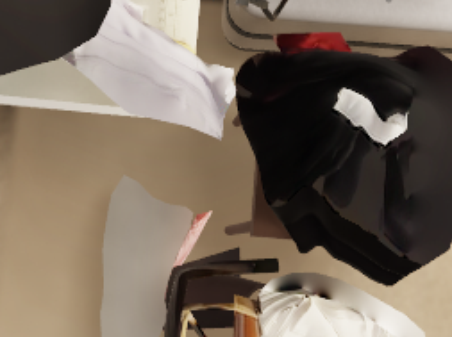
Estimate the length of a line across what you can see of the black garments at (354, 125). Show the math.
Real size ≈ 29.5 cm
Endpoints: (335, 258), (365, 53)
Apparent size = sqrt((365 - 335)^2 + (258 - 53)^2) = 207 px
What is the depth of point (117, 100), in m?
0.667
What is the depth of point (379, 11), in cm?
122.1
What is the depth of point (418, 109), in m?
0.916
